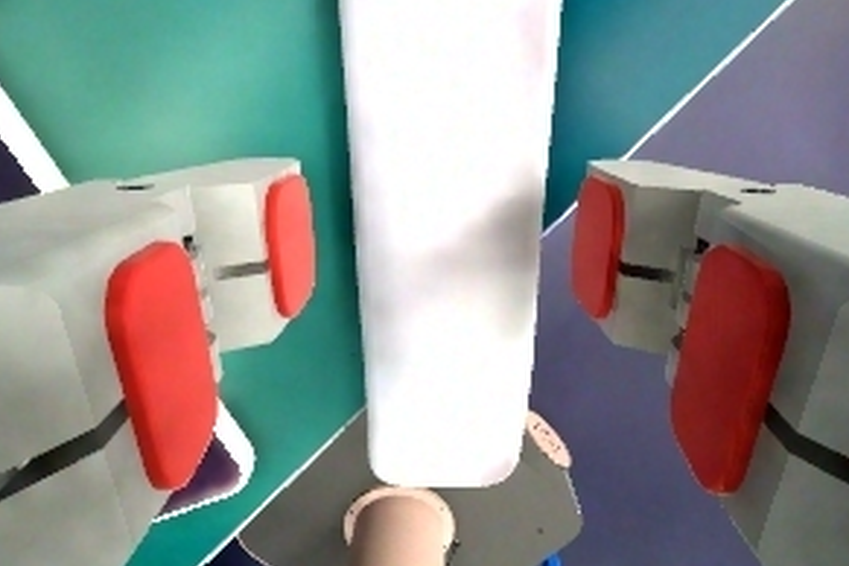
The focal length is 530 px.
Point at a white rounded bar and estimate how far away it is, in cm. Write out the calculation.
Location: (453, 223)
Endpoints: (347, 132), (551, 132)
Span in pixels = 551 - 347 = 204 px
True span ≈ 5.6 cm
Depth = focal length × true span / span in pixels = 530 × 5.6 / 204 = 14.5 cm
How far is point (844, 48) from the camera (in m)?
0.826
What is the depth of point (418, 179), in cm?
14.8
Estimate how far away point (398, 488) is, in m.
0.877
